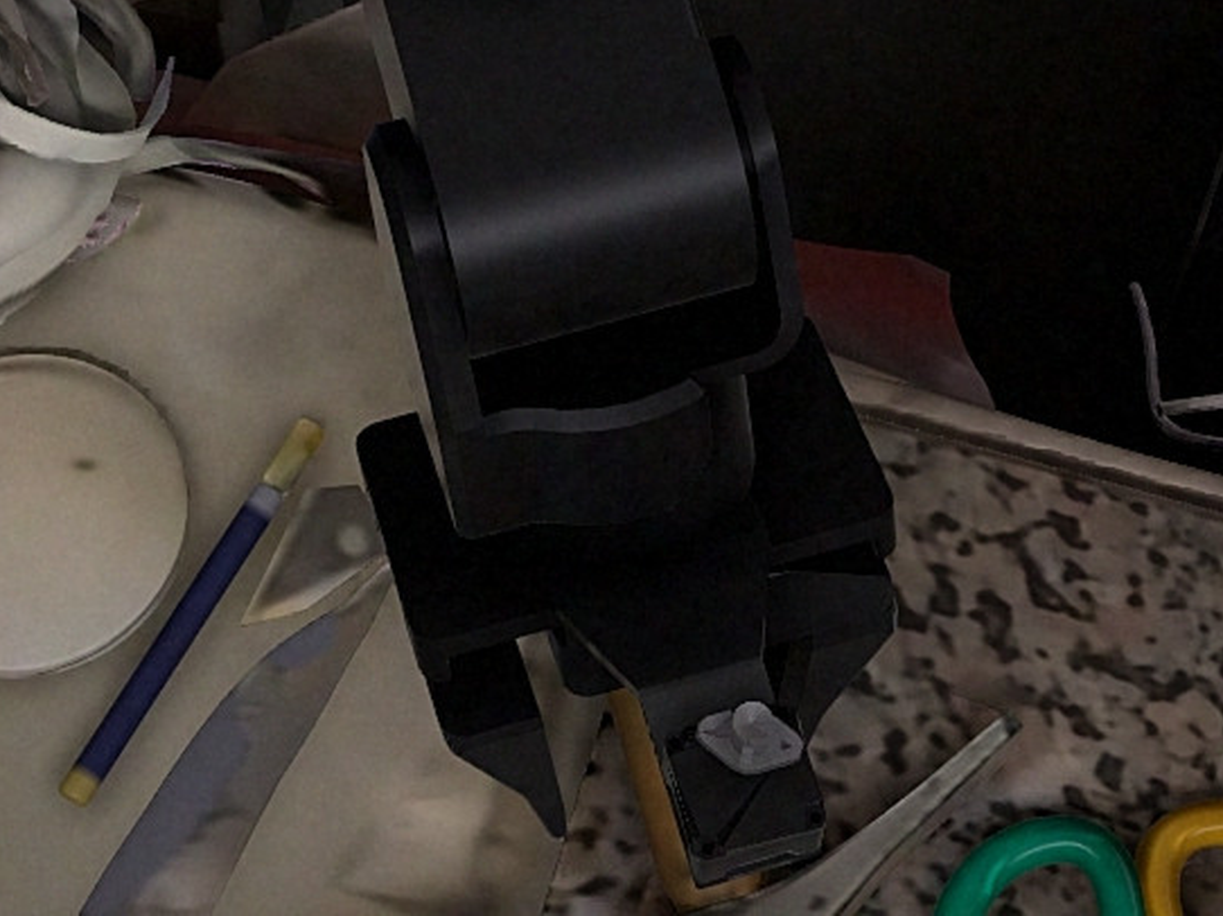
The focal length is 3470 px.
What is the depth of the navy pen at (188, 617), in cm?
82.1
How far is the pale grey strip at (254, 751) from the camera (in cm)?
84.9
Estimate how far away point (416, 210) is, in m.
0.65
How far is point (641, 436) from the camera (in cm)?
67.0
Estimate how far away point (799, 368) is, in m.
0.74
